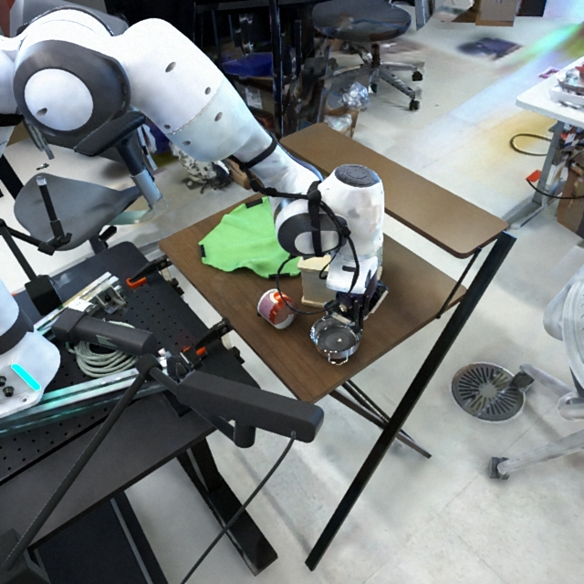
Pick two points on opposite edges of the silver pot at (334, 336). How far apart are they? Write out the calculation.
Physical span ≈ 9.7 cm
Edge pixels: (311, 330), (357, 348)
Span in pixels = sqrt((357 - 311)^2 + (348 - 330)^2) = 49 px
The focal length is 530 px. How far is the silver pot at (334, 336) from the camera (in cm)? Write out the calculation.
Depth = focal length * physical span / span in pixels = 530 * 9.7 / 49 = 104.9 cm
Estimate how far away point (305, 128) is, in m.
1.459
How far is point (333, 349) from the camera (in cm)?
104.6
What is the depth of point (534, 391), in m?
1.758
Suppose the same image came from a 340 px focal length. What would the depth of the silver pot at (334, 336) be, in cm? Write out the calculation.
Depth = focal length * physical span / span in pixels = 340 * 9.7 / 49 = 67.3 cm
